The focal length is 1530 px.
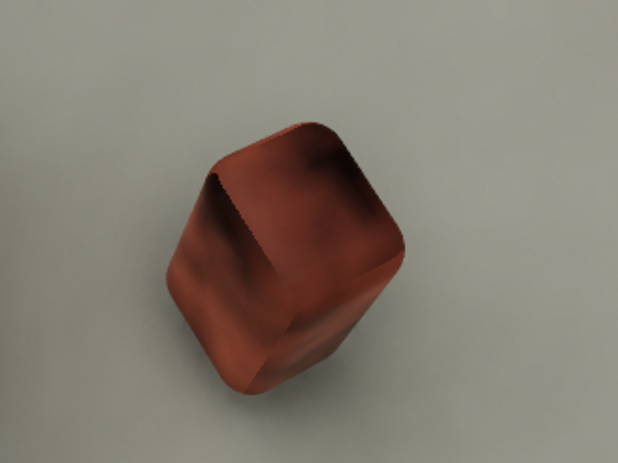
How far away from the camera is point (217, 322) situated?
0.209 metres

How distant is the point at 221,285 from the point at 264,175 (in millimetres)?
18

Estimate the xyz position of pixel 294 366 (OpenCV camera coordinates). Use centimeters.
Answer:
(-0.2, 1.8, 21.2)

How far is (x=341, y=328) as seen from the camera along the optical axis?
207 millimetres

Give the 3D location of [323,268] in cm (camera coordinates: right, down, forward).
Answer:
(0.2, 0.4, 18.8)

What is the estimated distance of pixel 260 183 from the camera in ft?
0.625

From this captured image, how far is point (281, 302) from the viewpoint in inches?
7.42

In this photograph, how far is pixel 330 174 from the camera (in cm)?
19.3

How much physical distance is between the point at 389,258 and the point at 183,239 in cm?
3.1

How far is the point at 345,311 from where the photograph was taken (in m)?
0.197

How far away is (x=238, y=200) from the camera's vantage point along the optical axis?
190 millimetres

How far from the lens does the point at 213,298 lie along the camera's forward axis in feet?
0.676

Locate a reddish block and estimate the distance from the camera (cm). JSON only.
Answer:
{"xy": [283, 232], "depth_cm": 18.9}
